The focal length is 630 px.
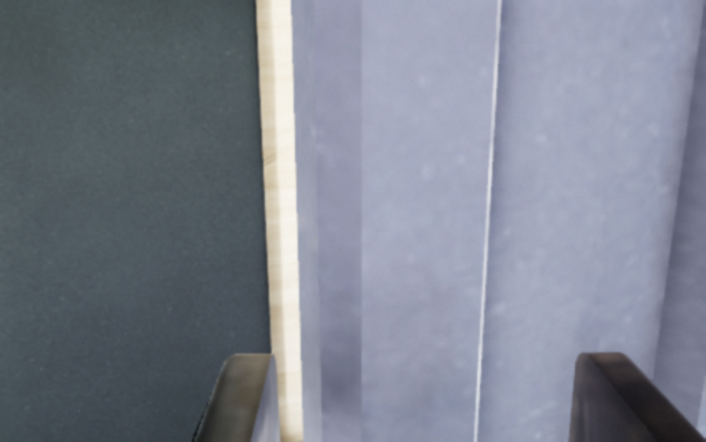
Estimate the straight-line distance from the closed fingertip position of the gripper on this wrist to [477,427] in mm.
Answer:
23

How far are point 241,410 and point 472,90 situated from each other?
0.051m

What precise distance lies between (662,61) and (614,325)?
47 mm

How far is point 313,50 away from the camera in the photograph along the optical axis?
0.084m

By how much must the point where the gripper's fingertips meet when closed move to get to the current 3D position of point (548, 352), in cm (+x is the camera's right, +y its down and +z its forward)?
(2.4, -0.4, 1.8)

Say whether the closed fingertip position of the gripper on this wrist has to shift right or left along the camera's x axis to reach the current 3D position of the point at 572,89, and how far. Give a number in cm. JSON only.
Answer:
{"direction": "right", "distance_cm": 2.4}

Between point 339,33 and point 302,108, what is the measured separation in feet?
0.051

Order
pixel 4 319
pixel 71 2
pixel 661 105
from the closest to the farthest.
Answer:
pixel 661 105, pixel 71 2, pixel 4 319

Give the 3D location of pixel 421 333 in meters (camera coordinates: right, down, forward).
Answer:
(0.010, 0.017, 0.094)

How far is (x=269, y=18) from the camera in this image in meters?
0.299

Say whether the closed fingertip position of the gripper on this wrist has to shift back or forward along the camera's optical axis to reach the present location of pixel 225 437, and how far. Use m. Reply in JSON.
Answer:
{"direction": "back", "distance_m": 0.026}

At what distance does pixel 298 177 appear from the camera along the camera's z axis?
3.96 inches

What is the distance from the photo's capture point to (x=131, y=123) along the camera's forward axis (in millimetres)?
277

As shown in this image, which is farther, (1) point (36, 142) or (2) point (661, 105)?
(1) point (36, 142)

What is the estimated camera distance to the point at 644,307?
11.6 centimetres

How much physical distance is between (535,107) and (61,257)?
24.6 cm

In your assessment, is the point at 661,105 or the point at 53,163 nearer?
the point at 661,105

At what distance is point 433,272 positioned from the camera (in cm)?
9.2

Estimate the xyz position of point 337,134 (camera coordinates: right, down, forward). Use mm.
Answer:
(-2, -12, 85)

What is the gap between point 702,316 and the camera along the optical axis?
0.114m

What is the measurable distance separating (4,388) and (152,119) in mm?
142

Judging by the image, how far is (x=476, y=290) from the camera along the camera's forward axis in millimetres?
95

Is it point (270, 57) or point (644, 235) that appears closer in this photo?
point (644, 235)

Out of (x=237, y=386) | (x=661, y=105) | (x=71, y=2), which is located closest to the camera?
(x=237, y=386)

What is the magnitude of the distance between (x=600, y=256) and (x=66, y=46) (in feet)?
0.774

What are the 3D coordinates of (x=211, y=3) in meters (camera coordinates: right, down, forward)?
(-0.061, -0.094, 0.275)

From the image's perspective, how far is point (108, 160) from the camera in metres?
0.279
